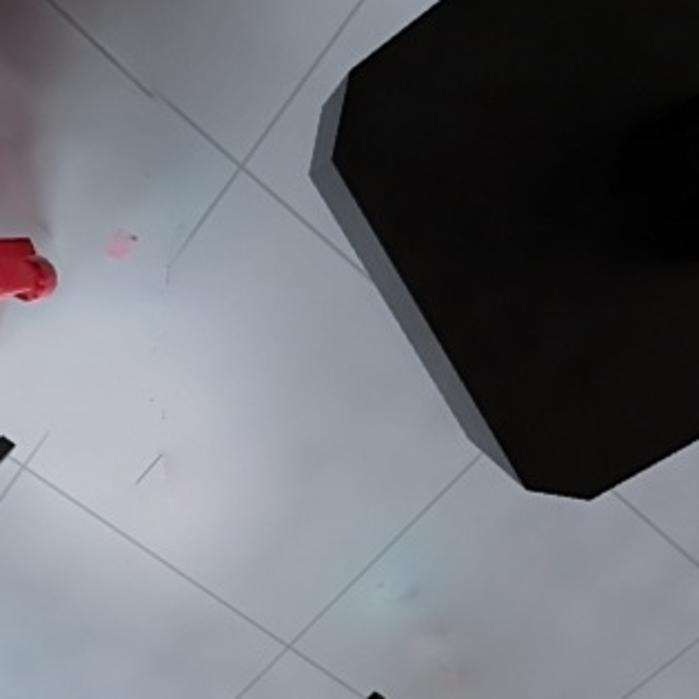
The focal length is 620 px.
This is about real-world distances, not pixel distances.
Distance (pixel (398,134), pixel (558,380)): 350 millimetres
sensor-to-pixel (558,380) distance: 831 millimetres
distance camera to pixel (478,152): 763 millimetres
depth at pixel (542,149): 777 millimetres
point-to-point distance pixel (631,469)–pixel (542,149): 413 millimetres
lens-to-pixel (664,52) distance: 786 millimetres
front-most of pixel (631,469), pixel (546,32): pixel (546,32)
